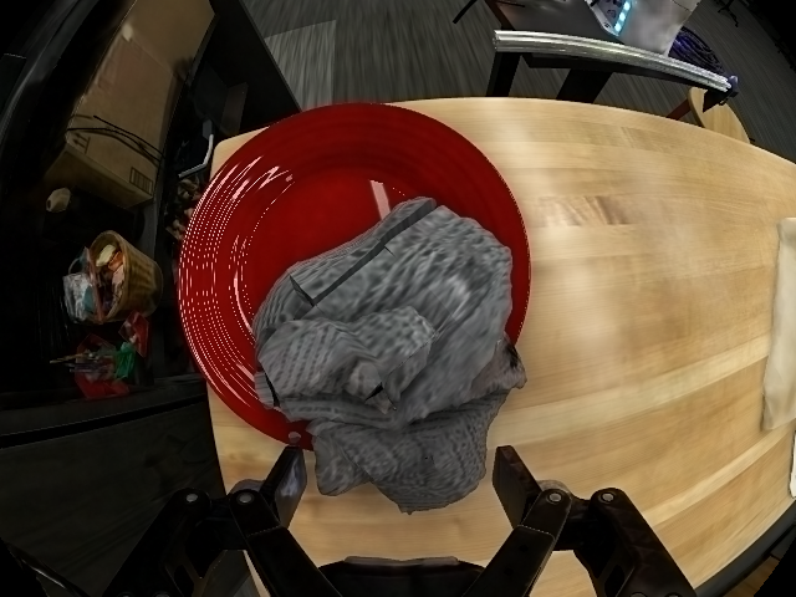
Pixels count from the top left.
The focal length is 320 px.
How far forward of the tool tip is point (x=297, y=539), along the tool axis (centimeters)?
~5.2 cm

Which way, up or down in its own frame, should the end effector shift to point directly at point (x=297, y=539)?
down

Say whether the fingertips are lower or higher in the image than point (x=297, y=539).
higher

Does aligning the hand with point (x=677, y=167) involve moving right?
yes

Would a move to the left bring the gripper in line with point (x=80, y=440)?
yes

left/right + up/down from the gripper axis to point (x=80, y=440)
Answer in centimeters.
left by 40.9 cm, then down by 11.8 cm

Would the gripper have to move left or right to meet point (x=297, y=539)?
left

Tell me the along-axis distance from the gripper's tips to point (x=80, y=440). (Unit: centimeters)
~8.5 cm

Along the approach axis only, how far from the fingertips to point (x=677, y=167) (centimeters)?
~10.1 cm

